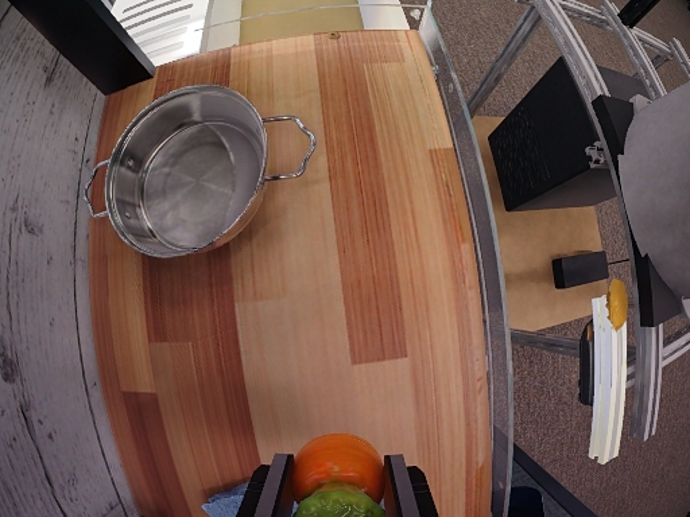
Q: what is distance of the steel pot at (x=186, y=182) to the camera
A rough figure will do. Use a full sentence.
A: The steel pot at (x=186, y=182) lies at roughly 17 centimeters from the camera.
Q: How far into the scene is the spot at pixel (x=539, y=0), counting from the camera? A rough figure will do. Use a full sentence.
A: From the viewpoint of this photo, the spot at pixel (x=539, y=0) is 22 centimeters away.
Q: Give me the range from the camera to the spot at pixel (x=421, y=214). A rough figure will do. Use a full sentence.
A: The depth at the spot at pixel (x=421, y=214) is 17 centimeters.
